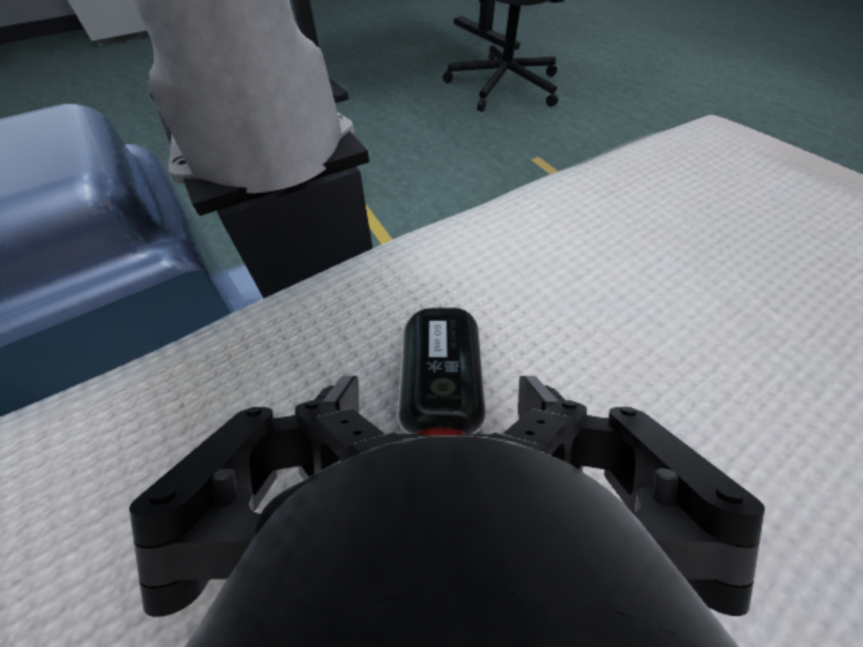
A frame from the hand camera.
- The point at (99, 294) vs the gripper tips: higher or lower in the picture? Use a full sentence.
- In the picture, the point at (99, 294) appears higher than the gripper tips.
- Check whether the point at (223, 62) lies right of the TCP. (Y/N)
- N
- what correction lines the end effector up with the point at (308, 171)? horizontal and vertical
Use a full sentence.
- Along its own axes, the gripper should go toward the point at (308, 171) by 121 mm to the left and 146 mm up.
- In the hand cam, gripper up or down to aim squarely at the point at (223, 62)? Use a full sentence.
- For pointing at the point at (223, 62), the required shift in the wrist image is up.
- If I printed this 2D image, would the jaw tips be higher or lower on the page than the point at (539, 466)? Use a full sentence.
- In the 2D image, the jaw tips appear higher than the point at (539, 466).
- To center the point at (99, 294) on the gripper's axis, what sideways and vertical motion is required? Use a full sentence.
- In the wrist camera view, aligning the jaws with the point at (99, 294) takes a move of 312 mm to the left and 32 mm up.
